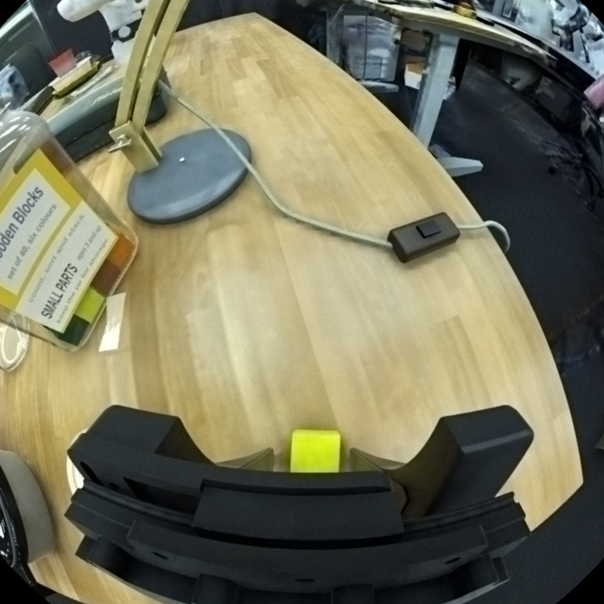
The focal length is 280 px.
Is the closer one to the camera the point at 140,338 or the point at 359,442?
the point at 359,442

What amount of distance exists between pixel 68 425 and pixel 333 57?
1949 millimetres

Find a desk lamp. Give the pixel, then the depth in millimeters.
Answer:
(208, 168), 228 millimeters

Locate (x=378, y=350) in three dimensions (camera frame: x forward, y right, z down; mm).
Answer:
(175, 50, 32)

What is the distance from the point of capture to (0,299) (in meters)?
0.10

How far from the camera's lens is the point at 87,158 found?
29.7cm

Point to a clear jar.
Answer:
(18, 239)

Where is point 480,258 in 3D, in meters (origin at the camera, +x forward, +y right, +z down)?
(0.196, 0.149, -0.035)

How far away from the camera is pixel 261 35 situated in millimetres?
467

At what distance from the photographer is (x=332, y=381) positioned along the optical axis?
0.17 m

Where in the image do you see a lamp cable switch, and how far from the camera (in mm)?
(420, 236), 186 mm

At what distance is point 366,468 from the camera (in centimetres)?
9.9

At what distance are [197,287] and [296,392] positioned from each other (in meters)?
0.11

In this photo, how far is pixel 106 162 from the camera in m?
0.28

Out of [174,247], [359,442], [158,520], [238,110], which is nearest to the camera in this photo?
[158,520]

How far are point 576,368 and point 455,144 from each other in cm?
135.1

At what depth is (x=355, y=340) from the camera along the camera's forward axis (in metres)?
0.18

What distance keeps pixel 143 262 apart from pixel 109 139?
264 mm

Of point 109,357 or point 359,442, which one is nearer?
point 359,442

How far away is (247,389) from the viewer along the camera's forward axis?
0.558 feet
